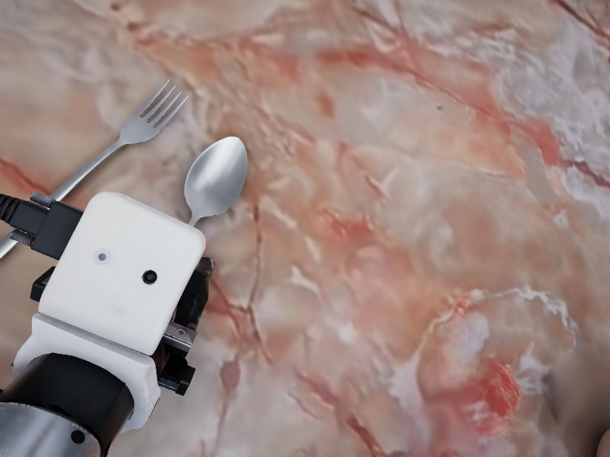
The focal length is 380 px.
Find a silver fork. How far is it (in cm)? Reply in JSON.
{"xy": [130, 134], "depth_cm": 29.6}
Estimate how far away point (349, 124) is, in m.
0.361
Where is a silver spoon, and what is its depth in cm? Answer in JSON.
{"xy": [221, 171], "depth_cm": 30.8}
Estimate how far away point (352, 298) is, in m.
0.318
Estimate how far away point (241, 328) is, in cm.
28.8
